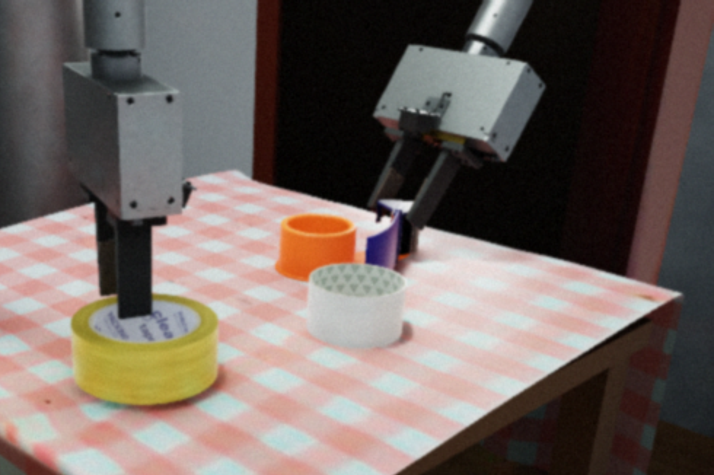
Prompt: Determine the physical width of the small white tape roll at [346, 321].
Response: 78 mm

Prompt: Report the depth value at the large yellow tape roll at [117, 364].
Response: 680 mm

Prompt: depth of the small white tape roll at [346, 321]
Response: 779 mm

